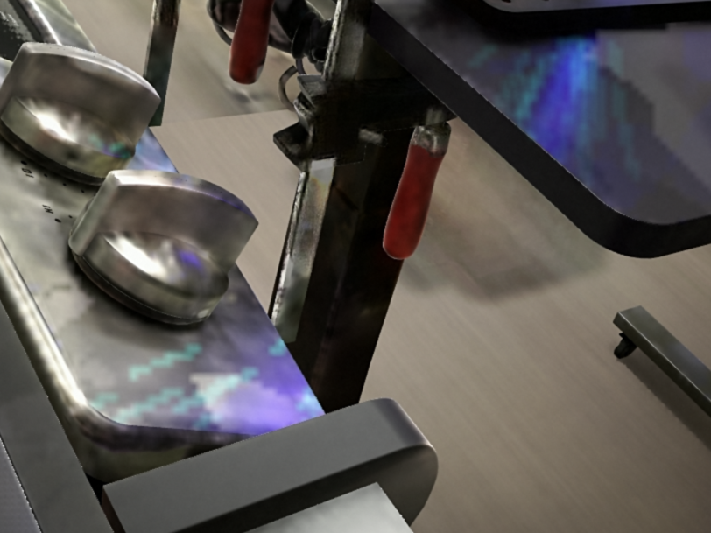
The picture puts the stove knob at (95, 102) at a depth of 34.3 cm.
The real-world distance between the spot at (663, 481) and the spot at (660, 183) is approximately 130.0 cm.
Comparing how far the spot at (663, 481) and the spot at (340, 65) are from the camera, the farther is the spot at (663, 481).
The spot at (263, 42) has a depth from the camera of 70.5 cm.
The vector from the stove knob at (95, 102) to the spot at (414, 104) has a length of 20.9 cm.
